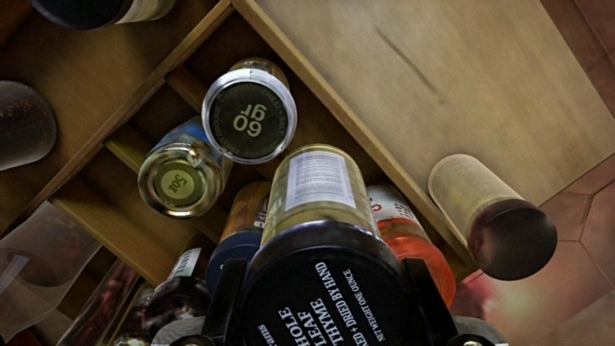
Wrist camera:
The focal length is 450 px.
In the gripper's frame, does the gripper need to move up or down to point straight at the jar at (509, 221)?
Down.
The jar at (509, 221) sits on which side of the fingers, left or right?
Right.
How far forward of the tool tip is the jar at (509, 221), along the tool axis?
About 11.1 cm.
